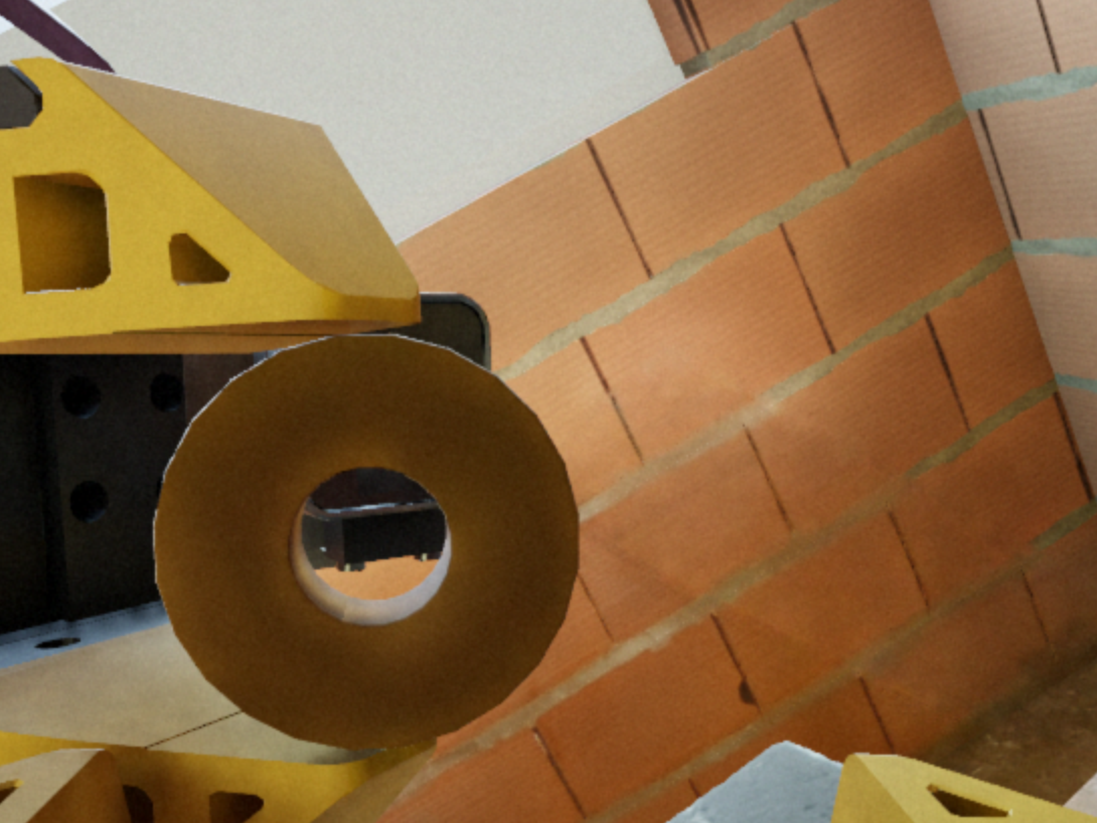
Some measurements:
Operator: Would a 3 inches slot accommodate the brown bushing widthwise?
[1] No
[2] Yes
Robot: [2] Yes
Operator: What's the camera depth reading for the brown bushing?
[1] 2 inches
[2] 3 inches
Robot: [2] 3 inches
